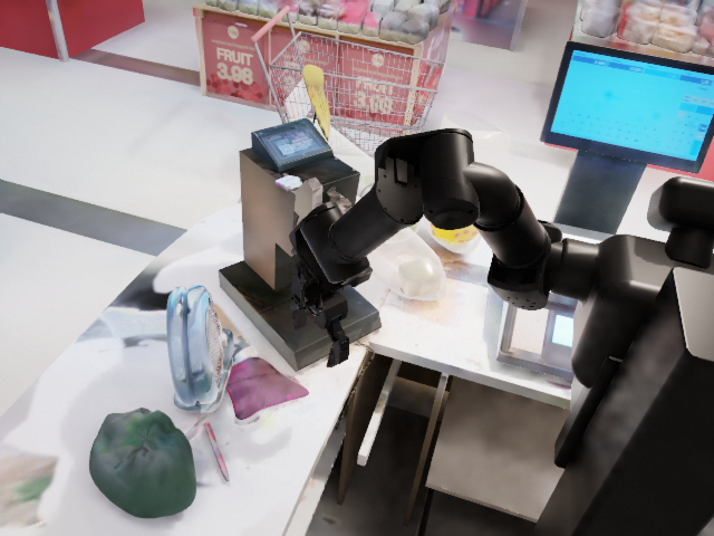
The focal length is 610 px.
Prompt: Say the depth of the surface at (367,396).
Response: Approximately 1.84 meters.

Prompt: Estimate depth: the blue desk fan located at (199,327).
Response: Approximately 1.15 meters.

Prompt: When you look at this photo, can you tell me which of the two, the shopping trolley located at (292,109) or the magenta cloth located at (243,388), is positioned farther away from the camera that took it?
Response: The shopping trolley.

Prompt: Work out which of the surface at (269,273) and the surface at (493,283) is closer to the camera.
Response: The surface at (493,283).

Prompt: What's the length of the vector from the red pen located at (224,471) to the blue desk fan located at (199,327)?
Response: Approximately 0.28 meters.

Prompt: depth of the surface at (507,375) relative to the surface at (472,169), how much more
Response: Approximately 0.61 meters.

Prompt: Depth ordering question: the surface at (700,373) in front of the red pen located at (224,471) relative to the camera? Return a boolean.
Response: True

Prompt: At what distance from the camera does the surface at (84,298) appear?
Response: Approximately 2.56 meters.

